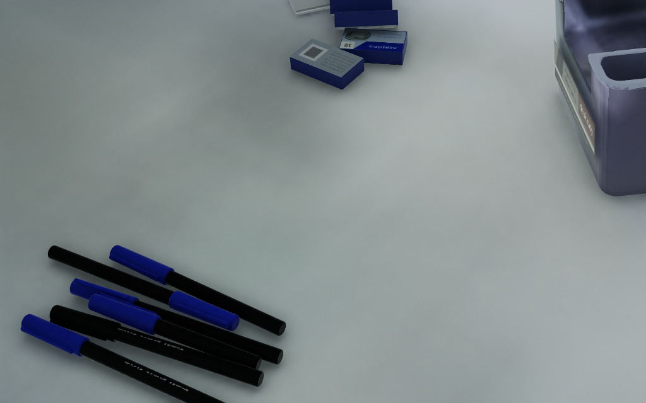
Question: Where along the depth axis is the black pen at [197, 359], counting from the camera in centimeters?
Answer: 60.6 cm

Question: For this image, is the staple box at [358, 19] less than 180 cm away from the camera?
Answer: Yes

Question: Is the spot at [635, 64] more than 45 cm from where the picture was taken?
Answer: Yes

Question: Need depth of the spot at [357, 39] from the camera. Measure in centimeters.
Answer: 82.8 cm

Question: depth from camera for the spot at [147, 266]
Measure in centimeters.
Answer: 66.0 cm

Question: Give me the range from the camera to the spot at [605, 193]. Measure in centimeters.
Answer: 70.0 cm

